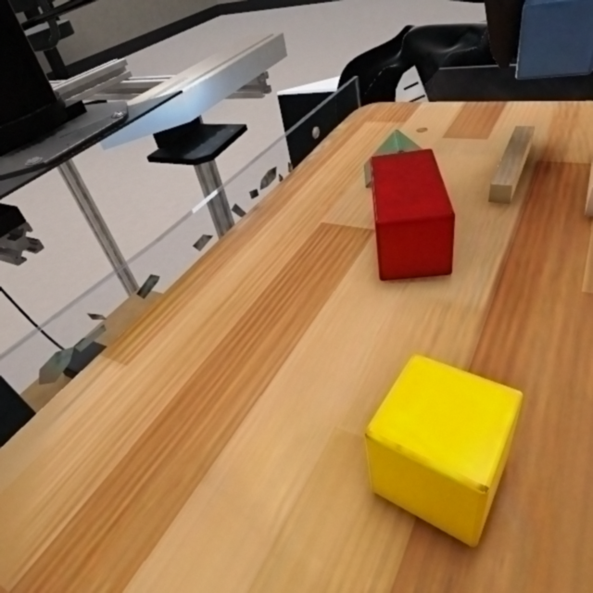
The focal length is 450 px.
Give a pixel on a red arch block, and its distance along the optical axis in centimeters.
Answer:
[428, 252], 18.0 centimeters

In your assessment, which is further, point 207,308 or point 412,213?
point 207,308

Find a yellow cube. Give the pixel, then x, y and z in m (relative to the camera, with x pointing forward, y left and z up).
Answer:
[431,405], at (0.108, -0.033, -0.026)

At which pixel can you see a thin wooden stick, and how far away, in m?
[514, 153], 0.235 m

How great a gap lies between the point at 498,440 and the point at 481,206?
15.3 cm

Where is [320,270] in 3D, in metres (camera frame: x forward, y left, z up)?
(0.207, -0.011, 0.012)

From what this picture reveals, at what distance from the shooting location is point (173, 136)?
363mm

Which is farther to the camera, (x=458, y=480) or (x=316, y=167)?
(x=316, y=167)

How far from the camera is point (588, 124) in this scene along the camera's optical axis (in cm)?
26.7

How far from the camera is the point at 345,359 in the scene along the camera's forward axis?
0.16 metres

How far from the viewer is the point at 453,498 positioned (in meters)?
0.10

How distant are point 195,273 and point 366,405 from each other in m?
0.12

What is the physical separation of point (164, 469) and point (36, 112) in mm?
237

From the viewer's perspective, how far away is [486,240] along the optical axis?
202 millimetres

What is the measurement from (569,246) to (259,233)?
0.14 meters

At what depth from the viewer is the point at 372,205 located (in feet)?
0.80

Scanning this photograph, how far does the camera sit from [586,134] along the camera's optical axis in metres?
0.26

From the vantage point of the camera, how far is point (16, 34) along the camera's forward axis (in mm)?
257

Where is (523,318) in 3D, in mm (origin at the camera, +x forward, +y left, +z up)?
(164, -83, -8)

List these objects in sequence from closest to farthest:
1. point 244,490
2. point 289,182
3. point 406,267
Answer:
point 244,490
point 406,267
point 289,182
